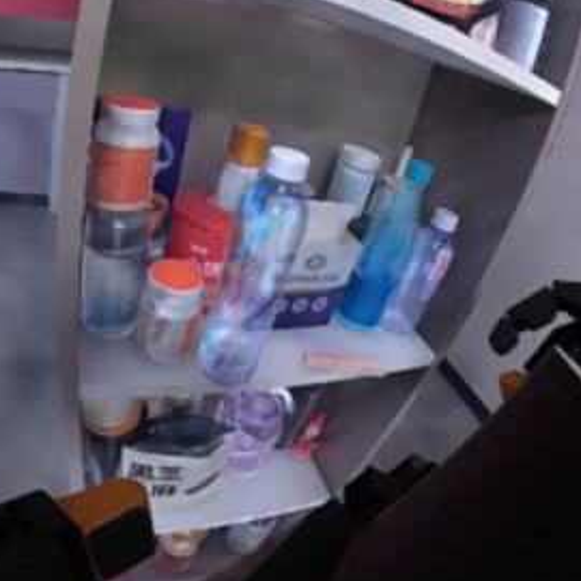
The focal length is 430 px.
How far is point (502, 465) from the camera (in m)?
0.02
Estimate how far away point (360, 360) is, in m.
0.47
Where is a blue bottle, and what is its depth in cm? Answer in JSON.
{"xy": [362, 285], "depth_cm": 50.7}
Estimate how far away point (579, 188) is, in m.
1.25
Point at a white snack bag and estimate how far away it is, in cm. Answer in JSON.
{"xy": [164, 461], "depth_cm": 54.5}
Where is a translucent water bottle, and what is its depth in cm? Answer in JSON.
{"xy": [224, 351], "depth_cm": 37.7}
